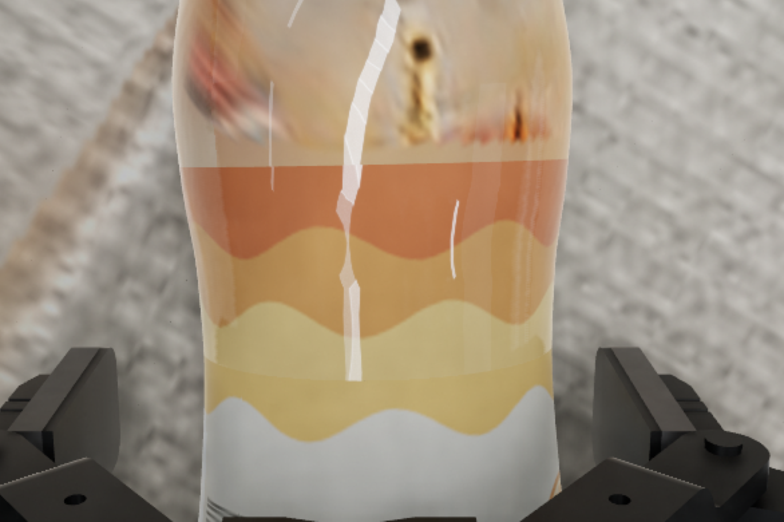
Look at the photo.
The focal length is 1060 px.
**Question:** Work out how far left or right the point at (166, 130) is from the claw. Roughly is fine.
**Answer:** It's 4 centimeters to the left.

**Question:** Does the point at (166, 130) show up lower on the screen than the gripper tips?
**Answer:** No.

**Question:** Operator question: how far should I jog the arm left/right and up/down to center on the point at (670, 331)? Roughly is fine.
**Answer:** The move is 7 centimeters to the right and 0 centimeters up.

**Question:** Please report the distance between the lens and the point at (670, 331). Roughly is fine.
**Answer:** Looks like 22 centimeters.

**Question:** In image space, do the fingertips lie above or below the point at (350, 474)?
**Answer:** The fingertips appear above the point at (350, 474) in the 2D image.

